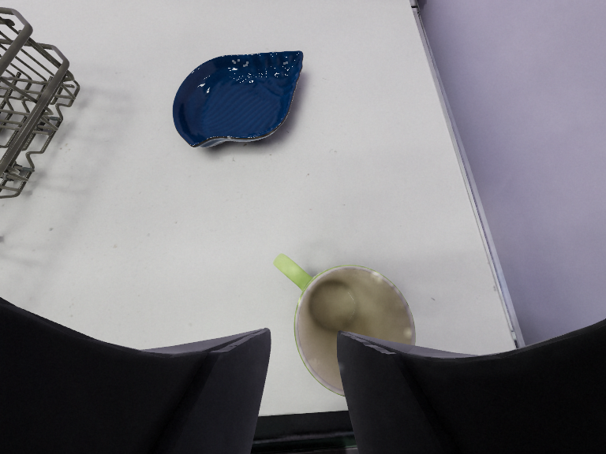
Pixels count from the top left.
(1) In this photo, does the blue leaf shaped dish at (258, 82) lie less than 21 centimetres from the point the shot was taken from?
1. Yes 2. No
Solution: 2
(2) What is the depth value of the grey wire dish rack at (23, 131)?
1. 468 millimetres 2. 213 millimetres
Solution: 2
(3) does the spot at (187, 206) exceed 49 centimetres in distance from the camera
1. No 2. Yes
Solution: 1
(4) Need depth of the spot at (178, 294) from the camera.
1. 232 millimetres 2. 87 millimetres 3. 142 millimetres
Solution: 1
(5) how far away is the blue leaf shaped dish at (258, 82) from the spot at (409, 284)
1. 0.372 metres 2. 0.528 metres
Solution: 1
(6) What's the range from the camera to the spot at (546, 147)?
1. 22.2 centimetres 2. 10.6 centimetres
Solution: 1
